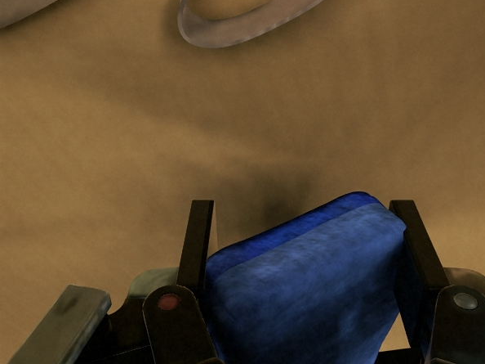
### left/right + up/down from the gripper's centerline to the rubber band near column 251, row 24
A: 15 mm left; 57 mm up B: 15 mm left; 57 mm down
A

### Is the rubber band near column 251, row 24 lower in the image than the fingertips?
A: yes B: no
B

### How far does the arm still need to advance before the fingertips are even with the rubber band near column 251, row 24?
13 mm

